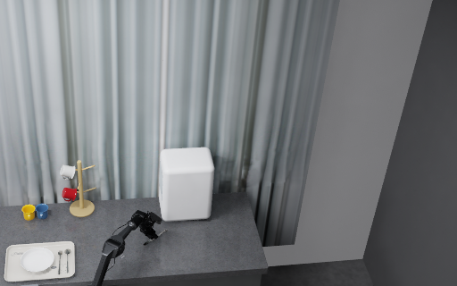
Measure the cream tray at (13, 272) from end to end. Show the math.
Real size ≈ 37.9 cm
Edges: (5, 264), (74, 259)
Size in pixels = √((74 − 5)² + (264 − 259)²) = 69 px
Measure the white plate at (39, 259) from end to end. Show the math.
Real size ≈ 17.8 cm
Edges: (20, 260), (53, 260)
Size in pixels = 53 − 20 = 33 px
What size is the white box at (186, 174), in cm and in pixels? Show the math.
Real size ≈ 43.9 cm
Edges: (186, 148), (186, 219)
Size in pixels = 219 − 148 = 71 px
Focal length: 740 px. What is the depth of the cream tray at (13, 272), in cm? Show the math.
Distance = focal length × real size ÷ size in pixels = 740 × 37.9 ÷ 69 = 406.5 cm
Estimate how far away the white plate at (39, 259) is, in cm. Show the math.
Distance = focal length × real size ÷ size in pixels = 740 × 17.8 ÷ 33 = 399.2 cm
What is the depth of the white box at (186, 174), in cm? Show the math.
Distance = focal length × real size ÷ size in pixels = 740 × 43.9 ÷ 71 = 457.5 cm
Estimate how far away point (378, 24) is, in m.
4.297
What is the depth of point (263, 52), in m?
4.157
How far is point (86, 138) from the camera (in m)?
4.308
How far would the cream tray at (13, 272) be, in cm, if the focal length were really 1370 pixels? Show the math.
Distance = focal length × real size ÷ size in pixels = 1370 × 37.9 ÷ 69 = 752.5 cm
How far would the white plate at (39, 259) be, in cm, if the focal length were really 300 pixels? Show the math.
Distance = focal length × real size ÷ size in pixels = 300 × 17.8 ÷ 33 = 161.8 cm
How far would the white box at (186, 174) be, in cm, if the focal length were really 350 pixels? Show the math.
Distance = focal length × real size ÷ size in pixels = 350 × 43.9 ÷ 71 = 216.4 cm
